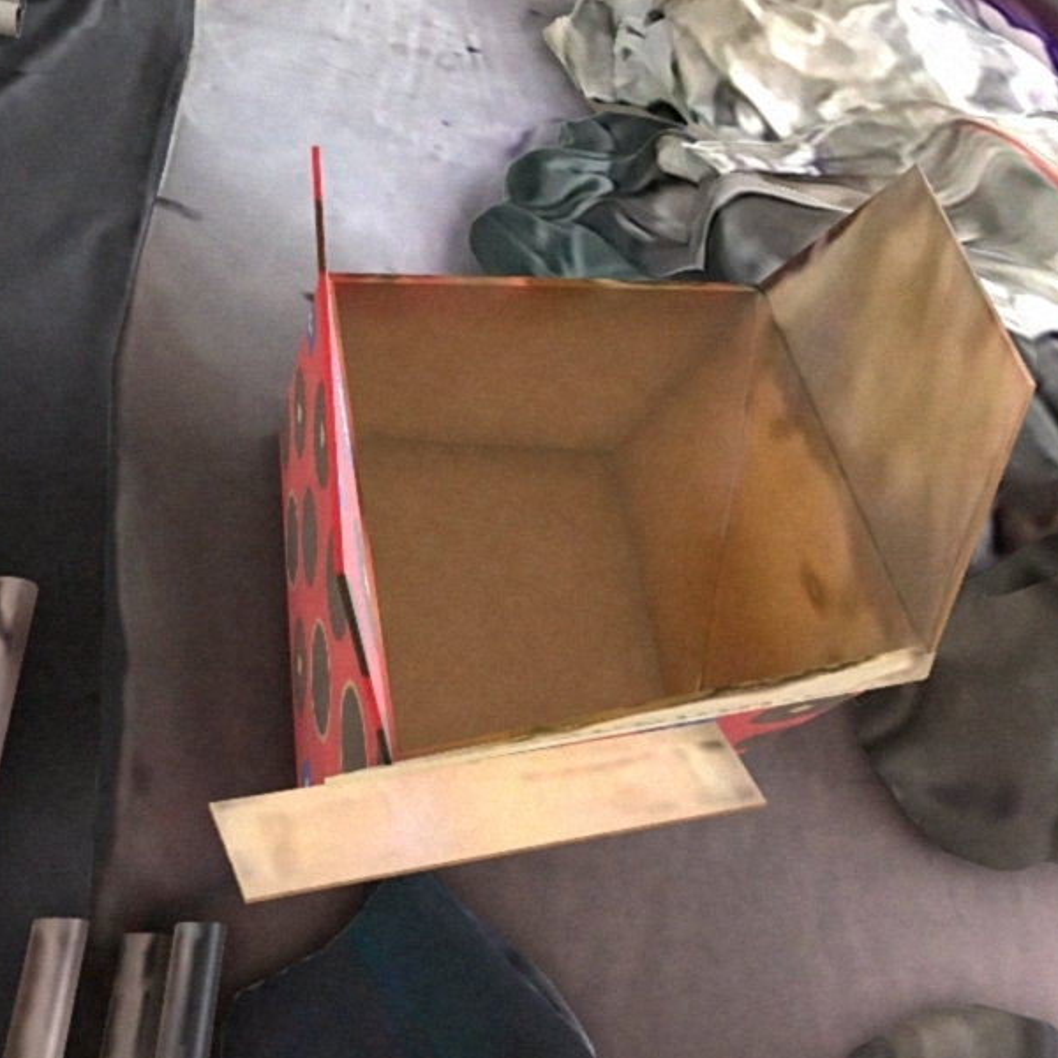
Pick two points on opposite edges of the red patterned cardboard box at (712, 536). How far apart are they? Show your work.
True size ≈ 18.6 cm
Opposite edges: (284, 524), (975, 544)
Size in the image = √((975 − 284)² + (544 − 524)²) = 691 px
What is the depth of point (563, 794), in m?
0.19
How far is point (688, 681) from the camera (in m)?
0.33
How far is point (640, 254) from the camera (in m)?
0.40
